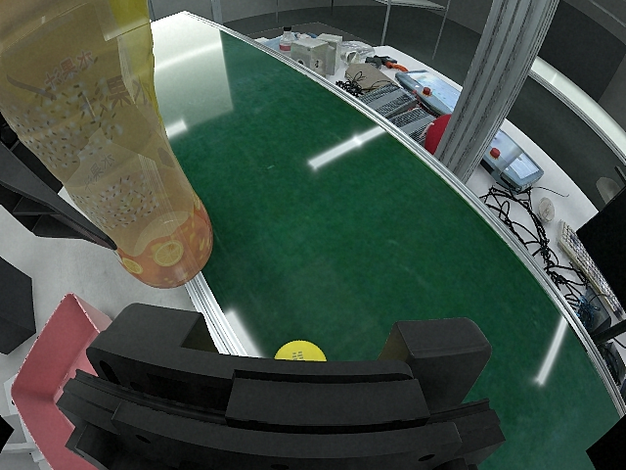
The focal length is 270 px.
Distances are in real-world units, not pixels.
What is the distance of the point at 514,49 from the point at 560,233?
0.696 m

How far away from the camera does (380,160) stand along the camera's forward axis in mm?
277

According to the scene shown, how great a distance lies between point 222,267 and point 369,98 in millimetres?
738

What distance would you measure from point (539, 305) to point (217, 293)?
0.972ft

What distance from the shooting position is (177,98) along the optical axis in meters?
0.341

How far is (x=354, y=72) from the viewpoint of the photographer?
3.013 feet

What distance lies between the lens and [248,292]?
19.8 cm

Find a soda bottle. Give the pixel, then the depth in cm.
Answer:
(290, 37), 76.1 cm

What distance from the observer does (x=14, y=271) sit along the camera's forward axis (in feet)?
1.032

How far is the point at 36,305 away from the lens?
1.137 feet

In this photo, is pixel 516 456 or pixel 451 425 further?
pixel 516 456

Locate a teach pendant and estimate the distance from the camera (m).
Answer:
(430, 92), 0.705 m

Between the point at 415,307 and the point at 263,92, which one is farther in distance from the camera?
the point at 263,92

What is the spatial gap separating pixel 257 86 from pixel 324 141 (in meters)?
0.162

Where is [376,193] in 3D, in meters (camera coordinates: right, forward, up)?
(0.060, 0.252, 0.040)

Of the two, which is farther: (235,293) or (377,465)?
(235,293)

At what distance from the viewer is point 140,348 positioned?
0.037 metres

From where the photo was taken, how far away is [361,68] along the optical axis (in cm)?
94.9

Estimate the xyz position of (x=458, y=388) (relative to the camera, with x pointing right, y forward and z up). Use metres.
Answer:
(0.032, 0.047, -0.033)
